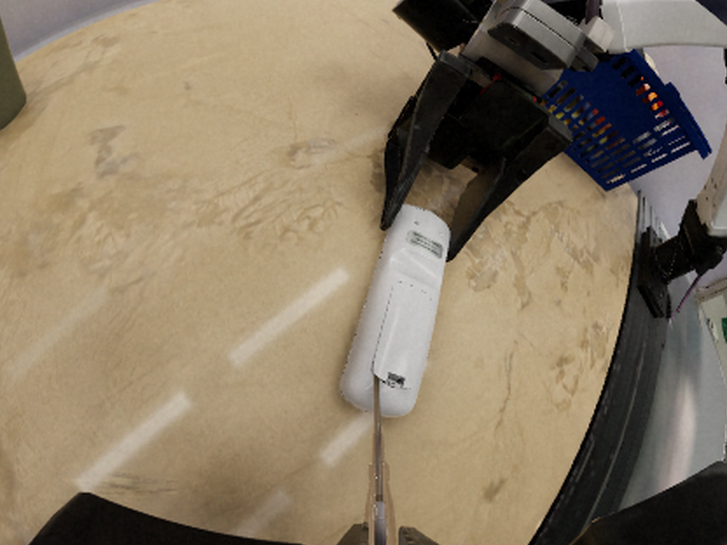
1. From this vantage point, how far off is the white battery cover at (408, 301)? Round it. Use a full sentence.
The white battery cover at (408, 301) lies at roughly 19 centimetres from the camera.
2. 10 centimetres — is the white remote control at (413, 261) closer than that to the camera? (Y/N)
N
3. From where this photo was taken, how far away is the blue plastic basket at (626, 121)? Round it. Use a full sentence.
The estimated depth of the blue plastic basket at (626, 121) from the camera is 32 centimetres.
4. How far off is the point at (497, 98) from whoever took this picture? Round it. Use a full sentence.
In camera coordinates, the point at (497, 98) has a depth of 17 centimetres.
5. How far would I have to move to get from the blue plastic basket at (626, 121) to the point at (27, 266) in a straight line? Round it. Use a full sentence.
The vector from the blue plastic basket at (626, 121) to the point at (27, 266) has a length of 64 centimetres.
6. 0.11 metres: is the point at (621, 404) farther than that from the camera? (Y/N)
Y
